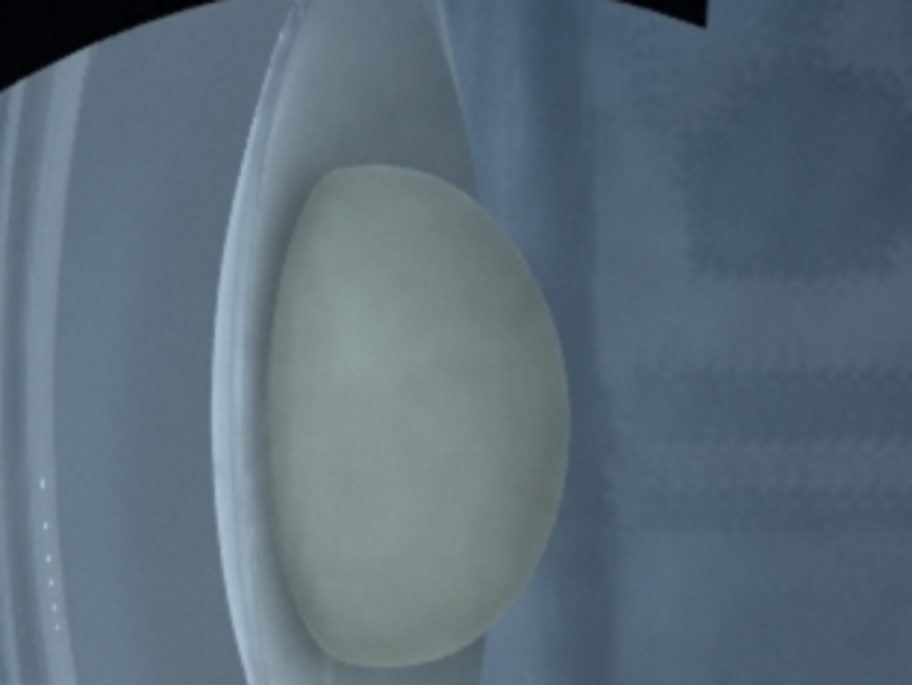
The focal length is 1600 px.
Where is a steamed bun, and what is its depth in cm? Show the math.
Position in the image: (375, 518)
Endpoints: (417, 170), (417, 663)
Size in pixels = 663 - 170 = 493 px
Actual size ~ 8.1 cm
Depth = focal length * actual size / size in pixels = 1600 * 8.1 / 493 = 26.3 cm
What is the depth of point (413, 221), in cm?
25.4
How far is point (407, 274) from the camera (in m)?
0.247
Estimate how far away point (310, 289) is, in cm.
24.5
